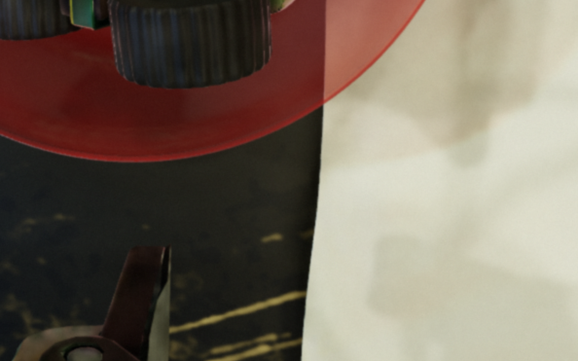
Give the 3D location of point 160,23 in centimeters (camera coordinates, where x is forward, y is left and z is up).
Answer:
(13.9, 2.1, 2.5)

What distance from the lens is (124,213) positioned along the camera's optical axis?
0.21 meters

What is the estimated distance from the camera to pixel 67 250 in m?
0.21

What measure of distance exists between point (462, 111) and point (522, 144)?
0.02 m

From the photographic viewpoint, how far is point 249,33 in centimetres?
14.5

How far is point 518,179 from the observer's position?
0.21m

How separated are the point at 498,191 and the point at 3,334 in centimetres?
13.0

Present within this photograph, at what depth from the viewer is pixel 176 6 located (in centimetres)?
14.0

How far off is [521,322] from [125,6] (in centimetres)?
13.4

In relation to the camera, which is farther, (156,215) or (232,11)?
(156,215)

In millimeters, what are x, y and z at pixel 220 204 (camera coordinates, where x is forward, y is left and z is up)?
(214, 17, -6)

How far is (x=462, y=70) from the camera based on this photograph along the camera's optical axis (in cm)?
20.3

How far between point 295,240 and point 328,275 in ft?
0.04

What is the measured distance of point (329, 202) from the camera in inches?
8.26

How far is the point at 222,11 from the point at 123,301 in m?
0.05

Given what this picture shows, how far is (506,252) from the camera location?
0.22 metres

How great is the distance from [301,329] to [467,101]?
0.07 meters

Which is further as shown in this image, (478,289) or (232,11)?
(478,289)

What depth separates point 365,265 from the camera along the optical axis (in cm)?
21.5

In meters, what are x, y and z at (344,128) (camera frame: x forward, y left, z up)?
(0.206, -0.013, 0.012)

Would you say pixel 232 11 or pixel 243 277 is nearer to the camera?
pixel 232 11
